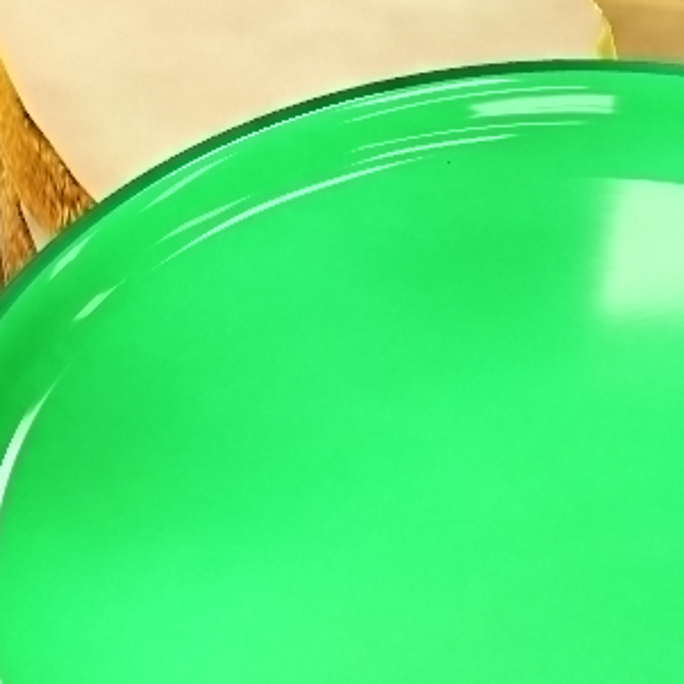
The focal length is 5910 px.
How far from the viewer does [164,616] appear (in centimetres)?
75.2

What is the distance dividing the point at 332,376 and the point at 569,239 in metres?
0.042

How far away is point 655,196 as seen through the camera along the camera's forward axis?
0.810 meters

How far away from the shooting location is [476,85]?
0.816 metres

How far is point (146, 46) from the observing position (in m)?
1.042

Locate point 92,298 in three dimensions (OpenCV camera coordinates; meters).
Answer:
(-0.034, -0.006, 0.793)

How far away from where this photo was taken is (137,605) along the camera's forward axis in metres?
0.754

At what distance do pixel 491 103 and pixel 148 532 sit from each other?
0.091 metres

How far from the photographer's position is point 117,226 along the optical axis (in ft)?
2.614

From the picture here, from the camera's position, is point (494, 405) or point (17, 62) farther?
point (17, 62)

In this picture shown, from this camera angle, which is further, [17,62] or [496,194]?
[17,62]

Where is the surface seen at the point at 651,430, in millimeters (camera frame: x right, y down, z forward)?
(40, 12, 773)

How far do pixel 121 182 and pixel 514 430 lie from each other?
255 mm

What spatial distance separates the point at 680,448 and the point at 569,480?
16 mm

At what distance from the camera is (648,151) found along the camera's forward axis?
81.6 cm

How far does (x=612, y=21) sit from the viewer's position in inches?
43.61
